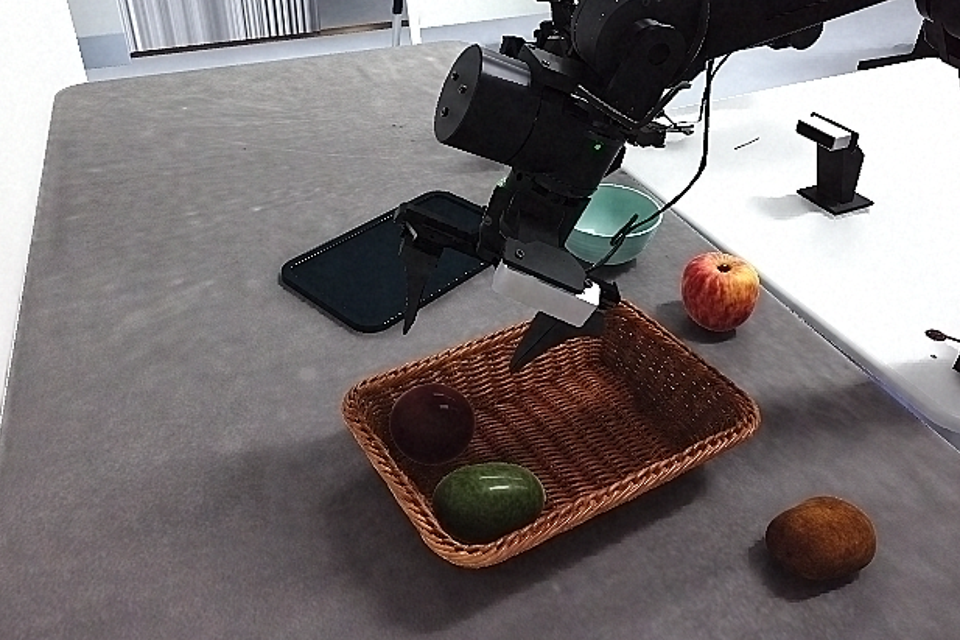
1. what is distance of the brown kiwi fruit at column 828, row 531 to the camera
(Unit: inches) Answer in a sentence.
It's about 21.4 inches away.
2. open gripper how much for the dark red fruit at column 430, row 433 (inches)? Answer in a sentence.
I'd estimate 2.7 inches.
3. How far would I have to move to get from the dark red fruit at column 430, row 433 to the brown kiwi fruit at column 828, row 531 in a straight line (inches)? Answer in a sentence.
They're about 11.3 inches apart.
